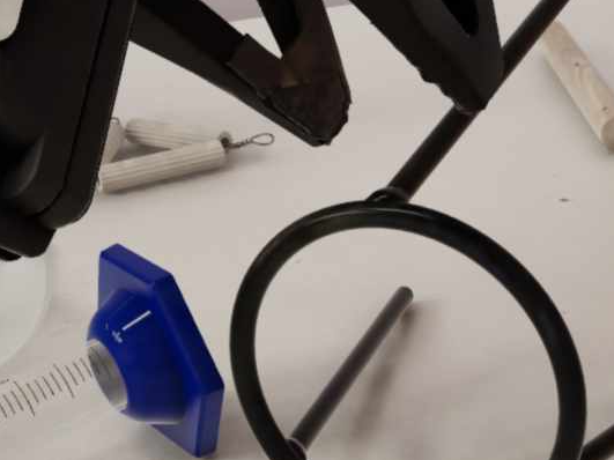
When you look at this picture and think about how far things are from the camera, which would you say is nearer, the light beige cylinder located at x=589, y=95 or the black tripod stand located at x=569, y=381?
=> black tripod stand
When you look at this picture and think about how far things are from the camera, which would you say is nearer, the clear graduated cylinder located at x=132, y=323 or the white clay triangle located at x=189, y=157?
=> clear graduated cylinder
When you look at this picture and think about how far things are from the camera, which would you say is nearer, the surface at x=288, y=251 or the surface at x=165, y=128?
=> surface at x=288, y=251
